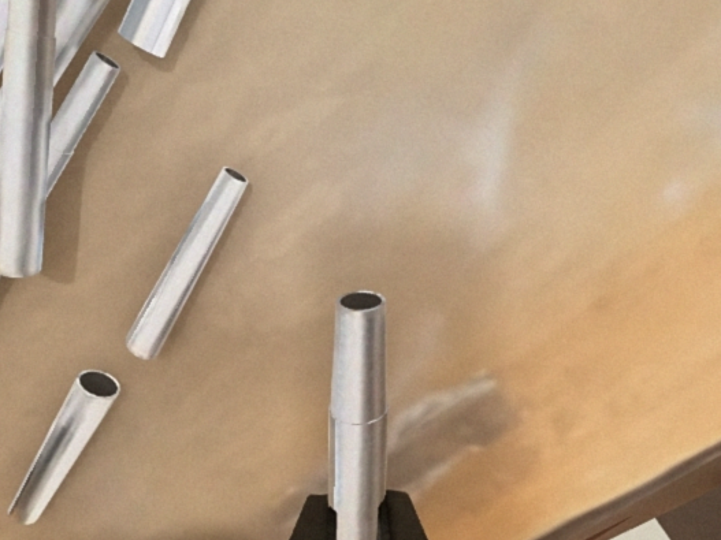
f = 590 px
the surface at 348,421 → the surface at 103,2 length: 0.077 m.
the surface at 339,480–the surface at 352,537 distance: 0.011 m.
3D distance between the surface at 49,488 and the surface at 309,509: 0.069 m.
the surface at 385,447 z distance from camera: 0.086 m.
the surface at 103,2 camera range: 0.093 m.
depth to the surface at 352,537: 0.089 m.
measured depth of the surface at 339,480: 0.086 m.
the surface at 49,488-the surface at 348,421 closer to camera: The surface at 348,421.
